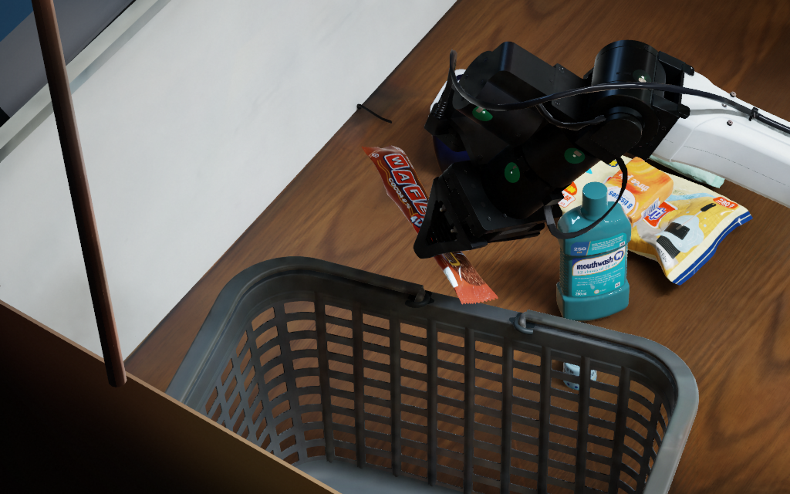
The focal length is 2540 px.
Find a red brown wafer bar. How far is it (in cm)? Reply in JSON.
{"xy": [413, 195], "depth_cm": 220.3}
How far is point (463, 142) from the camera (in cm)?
212.4
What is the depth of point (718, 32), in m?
2.914
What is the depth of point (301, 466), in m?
2.440
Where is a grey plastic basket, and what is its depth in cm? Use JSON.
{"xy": [258, 295], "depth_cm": 229.4}
